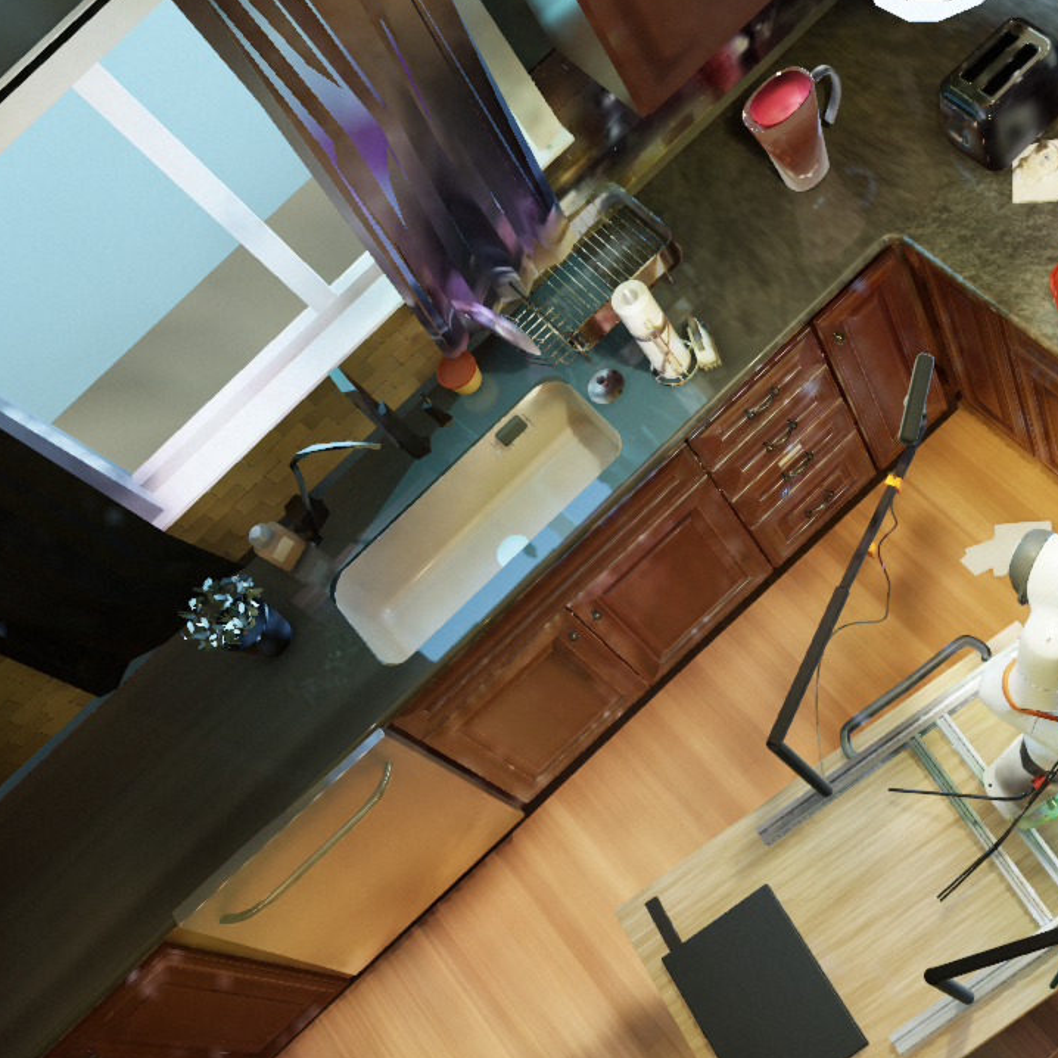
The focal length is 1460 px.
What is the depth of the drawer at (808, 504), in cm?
373.8
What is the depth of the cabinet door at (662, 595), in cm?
354.3
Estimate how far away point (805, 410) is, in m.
3.412
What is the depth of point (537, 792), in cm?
375.5
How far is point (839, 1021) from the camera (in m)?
2.728
